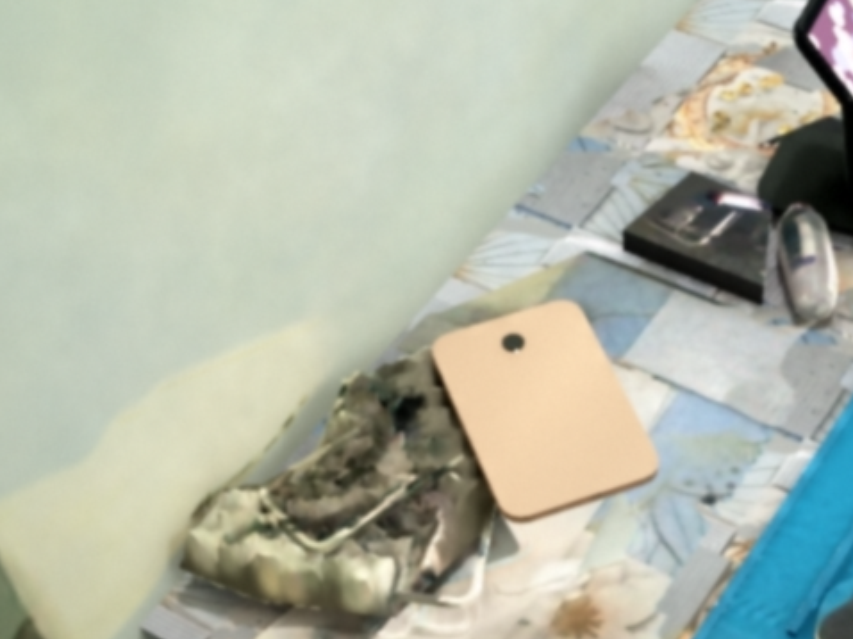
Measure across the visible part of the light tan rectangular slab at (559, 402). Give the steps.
True size ≈ 9.7 cm
Edges: (469, 443), (617, 377)
Size in the image = √((617 - 469)² + (443 - 377)²) = 162 px
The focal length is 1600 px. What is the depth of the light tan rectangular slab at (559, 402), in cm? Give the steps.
Distance from the camera = focal length × true size / size in the image = 1600 × 9.7 / 162 = 95.8 cm
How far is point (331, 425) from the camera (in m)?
0.941
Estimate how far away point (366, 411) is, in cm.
94.5
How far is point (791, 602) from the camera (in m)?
0.901
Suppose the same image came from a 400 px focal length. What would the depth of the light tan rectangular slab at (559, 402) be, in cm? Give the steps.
Distance from the camera = focal length × true size / size in the image = 400 × 9.7 / 162 = 24.0 cm
